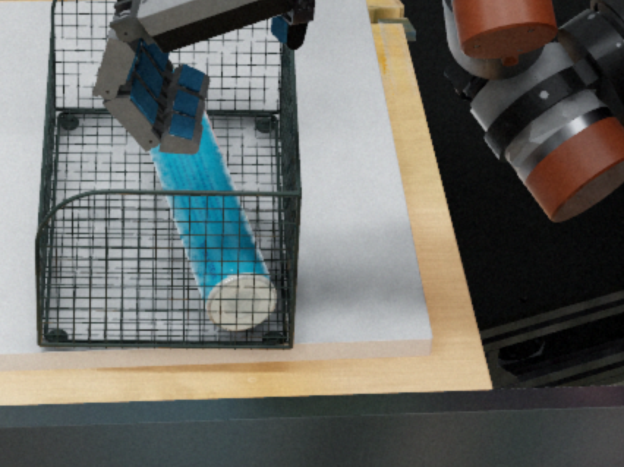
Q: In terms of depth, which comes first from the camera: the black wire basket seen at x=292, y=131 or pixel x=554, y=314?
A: The black wire basket seen at x=292, y=131
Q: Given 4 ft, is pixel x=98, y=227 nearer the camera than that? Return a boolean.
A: False
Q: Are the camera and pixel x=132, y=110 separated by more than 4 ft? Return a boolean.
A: True
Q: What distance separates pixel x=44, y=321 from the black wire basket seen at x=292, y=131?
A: Around 0.8 ft
